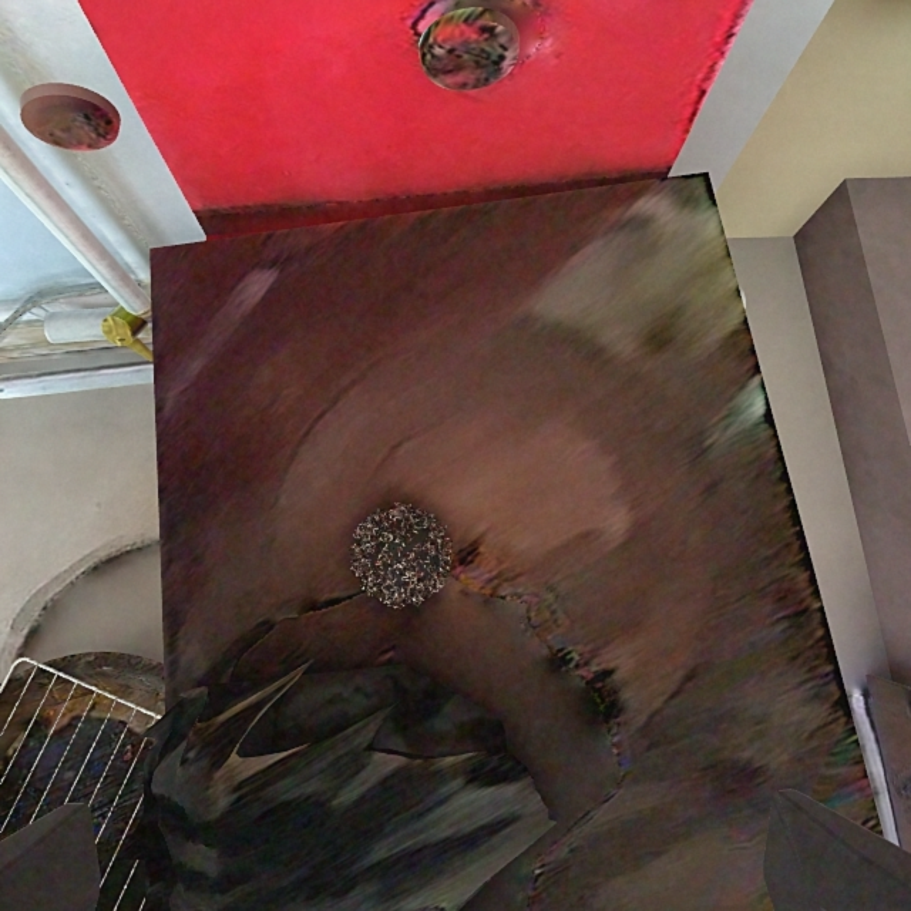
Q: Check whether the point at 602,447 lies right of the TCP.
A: Yes
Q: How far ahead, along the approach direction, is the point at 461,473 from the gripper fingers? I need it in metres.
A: About 0.356 metres
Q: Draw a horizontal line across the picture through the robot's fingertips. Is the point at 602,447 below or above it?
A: Above
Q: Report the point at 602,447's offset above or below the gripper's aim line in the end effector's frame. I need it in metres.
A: Down: 0.055 metres
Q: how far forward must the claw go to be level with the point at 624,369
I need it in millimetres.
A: About 390 millimetres
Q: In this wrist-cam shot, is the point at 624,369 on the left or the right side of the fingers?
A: Right
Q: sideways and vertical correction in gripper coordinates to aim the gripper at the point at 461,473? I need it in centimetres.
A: Right: 1.6 centimetres and down: 6.7 centimetres
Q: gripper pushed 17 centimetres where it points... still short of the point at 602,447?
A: Yes
